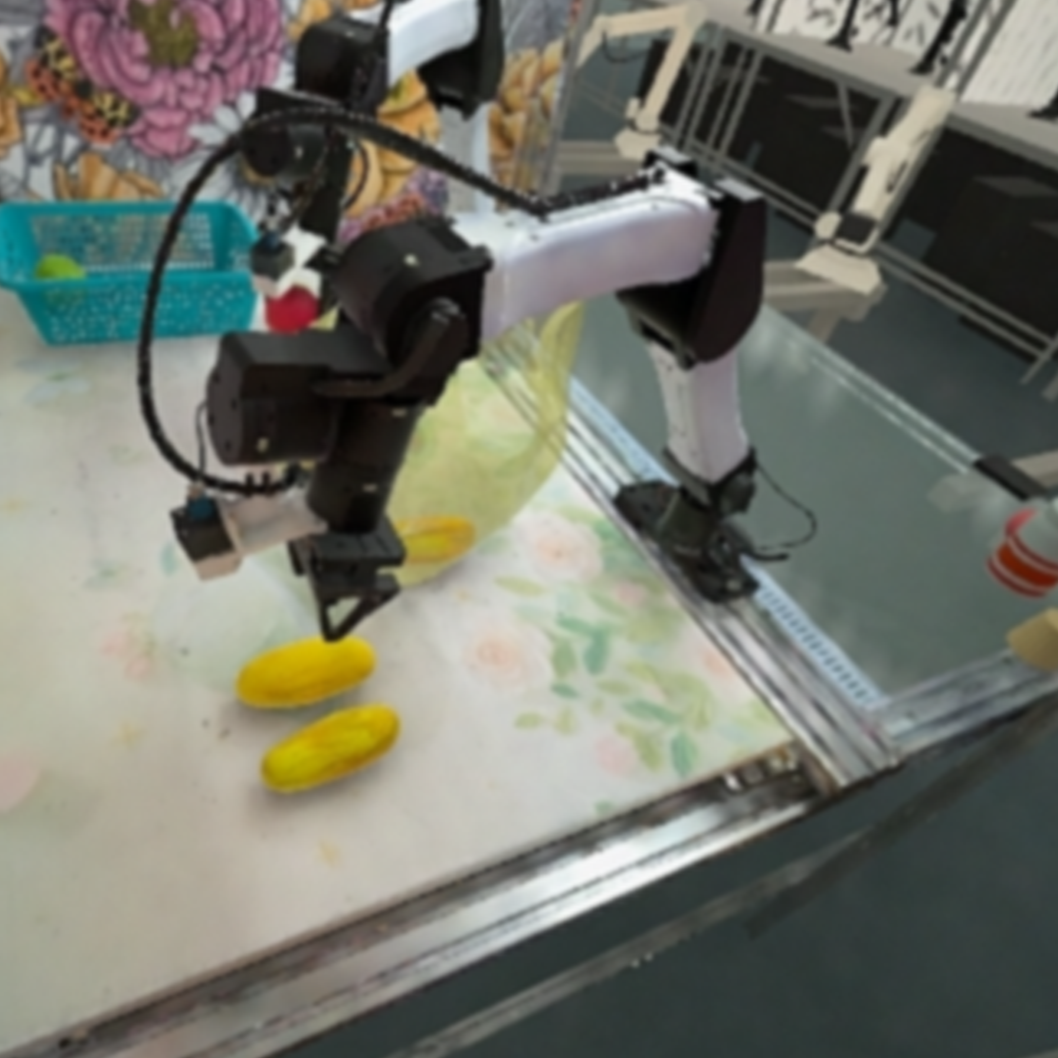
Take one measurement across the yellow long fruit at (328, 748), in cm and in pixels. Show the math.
True size ≈ 11.7 cm
Edge pixels: (262, 775), (399, 720)
Size in the image = sqrt((399 - 262)^2 + (775 - 720)^2) = 148 px
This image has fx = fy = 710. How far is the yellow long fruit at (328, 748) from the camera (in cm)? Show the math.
Depth = focal length * true size / size in the image = 710 * 11.7 / 148 = 56.1 cm
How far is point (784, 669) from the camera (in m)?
0.76
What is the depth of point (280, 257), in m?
0.69
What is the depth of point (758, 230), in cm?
46.1
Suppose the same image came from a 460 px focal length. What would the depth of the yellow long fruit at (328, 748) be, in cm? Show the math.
Depth = focal length * true size / size in the image = 460 * 11.7 / 148 = 36.4 cm
